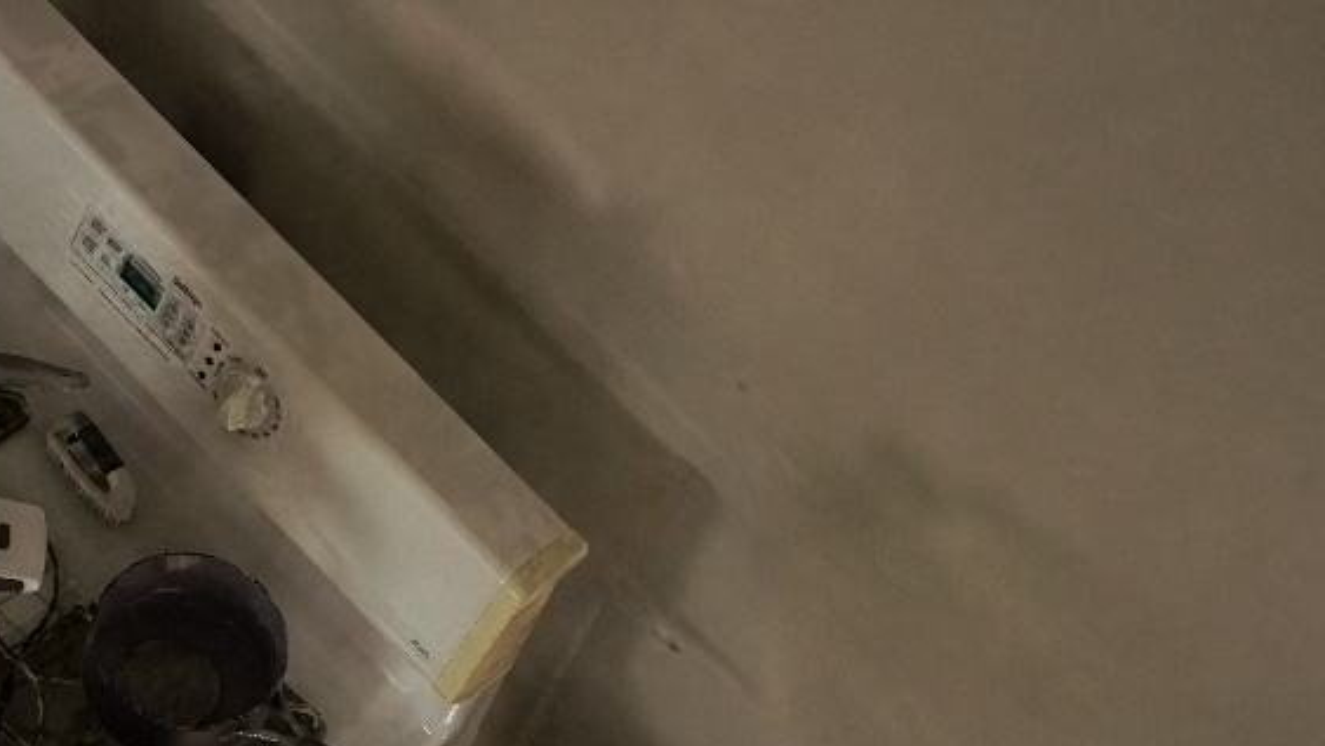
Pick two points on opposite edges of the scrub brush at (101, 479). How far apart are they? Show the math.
True span ≈ 10.8 cm
Endpoints: (59, 421), (129, 516)
Apparent span = √((129 − 59)² + (516 − 421)²) = 118 px
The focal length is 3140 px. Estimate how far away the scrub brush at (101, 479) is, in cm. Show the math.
Depth = focal length × true span ÷ apparent span = 3140 × 10.8 ÷ 118 = 287.4 cm
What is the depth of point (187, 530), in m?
2.77
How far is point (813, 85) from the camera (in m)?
2.24
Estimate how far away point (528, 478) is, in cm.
279.7
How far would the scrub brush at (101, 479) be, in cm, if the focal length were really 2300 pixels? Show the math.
Depth = focal length × true span ÷ apparent span = 2300 × 10.8 ÷ 118 = 210.5 cm
